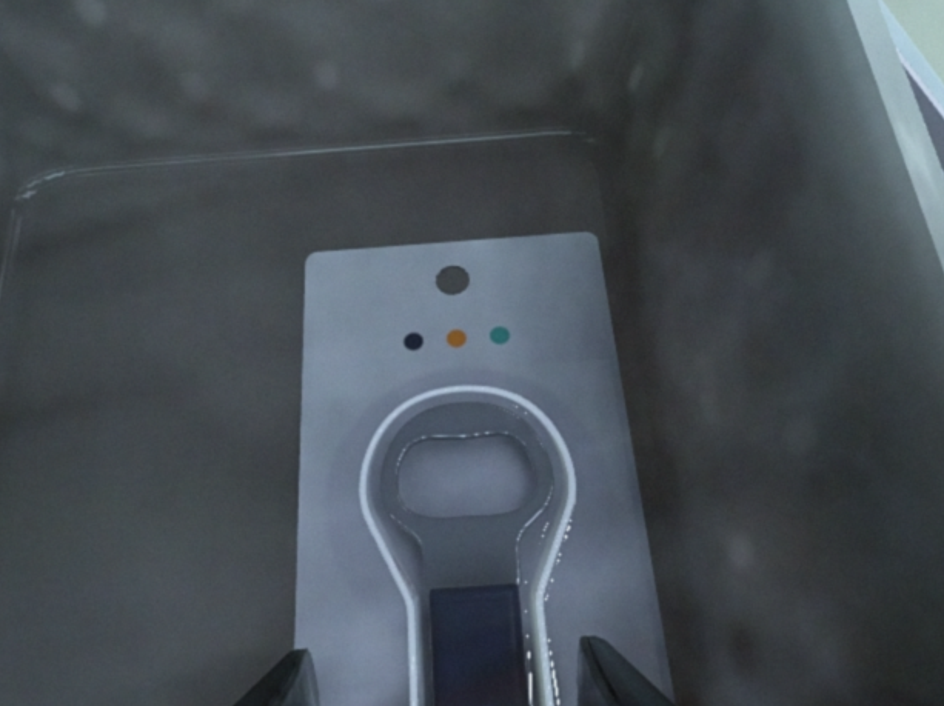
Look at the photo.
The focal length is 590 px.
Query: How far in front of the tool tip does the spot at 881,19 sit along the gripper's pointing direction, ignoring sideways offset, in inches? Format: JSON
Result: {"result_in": 1.1}
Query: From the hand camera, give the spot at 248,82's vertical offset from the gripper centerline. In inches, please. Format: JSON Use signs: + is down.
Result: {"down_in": -3.9}
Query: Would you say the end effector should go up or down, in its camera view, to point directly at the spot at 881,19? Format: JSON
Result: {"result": "up"}
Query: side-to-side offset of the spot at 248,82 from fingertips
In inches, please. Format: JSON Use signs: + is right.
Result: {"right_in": -1.8}
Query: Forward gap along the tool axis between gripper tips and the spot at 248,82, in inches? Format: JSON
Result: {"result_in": 3.6}
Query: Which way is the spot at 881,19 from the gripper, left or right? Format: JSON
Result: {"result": "right"}
